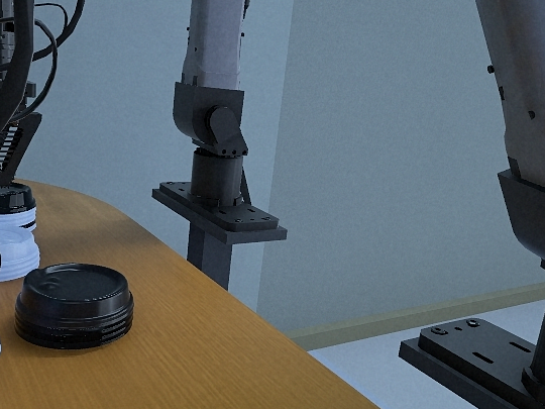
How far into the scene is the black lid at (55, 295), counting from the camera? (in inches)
14.6 inches, roughly.

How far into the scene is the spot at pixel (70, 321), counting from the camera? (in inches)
14.0 inches, roughly.

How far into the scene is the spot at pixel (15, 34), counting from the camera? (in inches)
6.5 inches, roughly.

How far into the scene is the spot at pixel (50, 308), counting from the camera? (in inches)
14.0 inches, roughly.

